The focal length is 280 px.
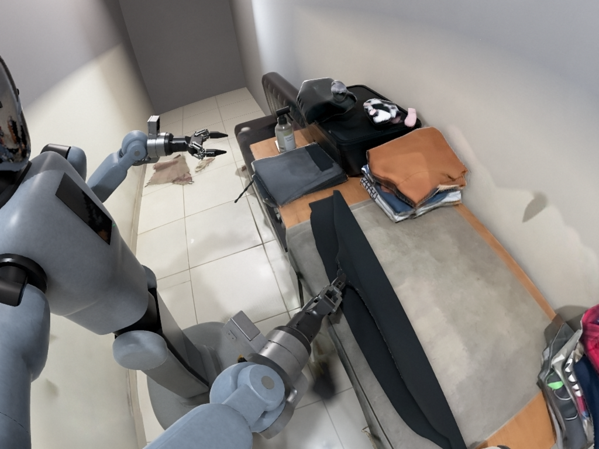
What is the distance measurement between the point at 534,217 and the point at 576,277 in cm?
16.0

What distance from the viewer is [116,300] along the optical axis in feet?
1.509

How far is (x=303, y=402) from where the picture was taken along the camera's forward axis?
1.175 meters

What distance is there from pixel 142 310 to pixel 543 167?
87.4 centimetres

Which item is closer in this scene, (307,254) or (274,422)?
(274,422)

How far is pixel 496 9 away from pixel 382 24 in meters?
0.422

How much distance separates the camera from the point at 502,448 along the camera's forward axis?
0.241 m

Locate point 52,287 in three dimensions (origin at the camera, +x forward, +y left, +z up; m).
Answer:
(0.325, 0.393, -0.101)

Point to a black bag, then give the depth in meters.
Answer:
(320, 107), 0.737 meters

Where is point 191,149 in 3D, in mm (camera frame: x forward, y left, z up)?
(759, 311, 215)

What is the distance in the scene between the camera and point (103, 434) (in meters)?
0.775

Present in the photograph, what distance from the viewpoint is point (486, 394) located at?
369 millimetres

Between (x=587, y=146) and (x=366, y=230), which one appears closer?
(x=587, y=146)

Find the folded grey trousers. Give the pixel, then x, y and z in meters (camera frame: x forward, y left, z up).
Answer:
(285, 184), at (0.759, 0.039, 0.108)

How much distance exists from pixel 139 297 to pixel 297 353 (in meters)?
0.378

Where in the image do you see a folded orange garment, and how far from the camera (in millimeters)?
[431, 162], 610 millimeters

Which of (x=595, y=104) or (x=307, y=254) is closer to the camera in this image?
(x=595, y=104)

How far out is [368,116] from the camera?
0.721 m

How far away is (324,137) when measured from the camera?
0.779 meters

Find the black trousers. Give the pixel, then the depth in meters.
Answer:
[403, 366], 0.433 meters

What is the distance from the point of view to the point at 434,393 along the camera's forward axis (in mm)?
390
